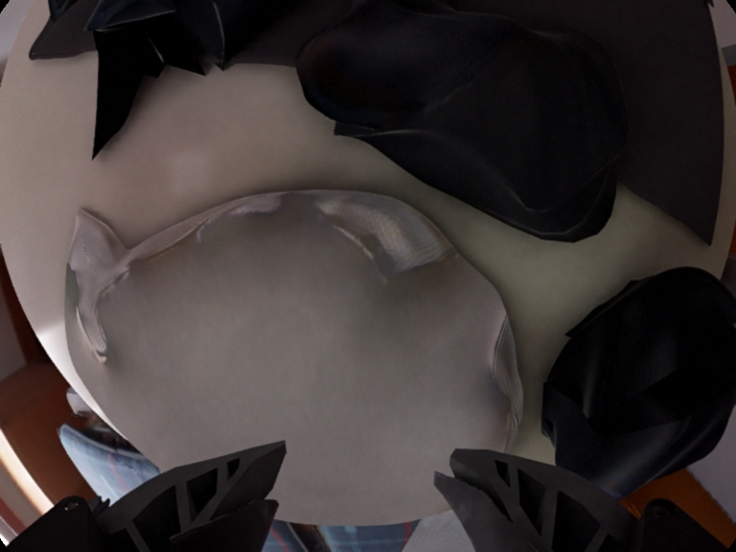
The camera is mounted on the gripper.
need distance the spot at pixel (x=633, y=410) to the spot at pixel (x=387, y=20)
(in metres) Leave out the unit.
0.229

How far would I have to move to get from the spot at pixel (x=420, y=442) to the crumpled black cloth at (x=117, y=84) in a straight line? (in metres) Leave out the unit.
0.278

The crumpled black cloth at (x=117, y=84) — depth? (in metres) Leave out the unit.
0.113

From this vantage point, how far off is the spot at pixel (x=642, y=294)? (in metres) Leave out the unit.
0.122

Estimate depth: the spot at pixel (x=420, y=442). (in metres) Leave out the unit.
0.166

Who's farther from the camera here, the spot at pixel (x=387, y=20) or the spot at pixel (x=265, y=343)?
spot at pixel (x=265, y=343)

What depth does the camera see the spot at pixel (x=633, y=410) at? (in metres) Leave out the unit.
0.112

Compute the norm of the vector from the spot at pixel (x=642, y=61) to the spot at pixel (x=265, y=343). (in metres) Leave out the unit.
0.313

